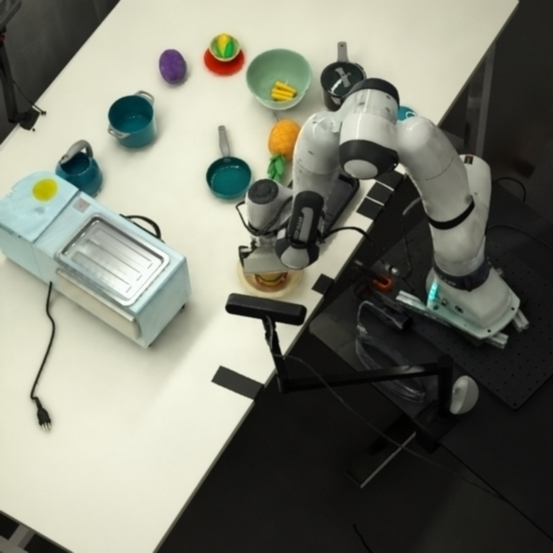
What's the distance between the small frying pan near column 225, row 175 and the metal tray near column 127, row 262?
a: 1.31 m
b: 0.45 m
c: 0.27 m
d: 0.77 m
b
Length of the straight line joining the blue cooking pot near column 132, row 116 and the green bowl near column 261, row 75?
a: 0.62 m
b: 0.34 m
b
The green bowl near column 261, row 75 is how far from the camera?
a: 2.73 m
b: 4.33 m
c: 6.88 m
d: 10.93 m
b
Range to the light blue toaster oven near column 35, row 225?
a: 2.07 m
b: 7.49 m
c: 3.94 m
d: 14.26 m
c
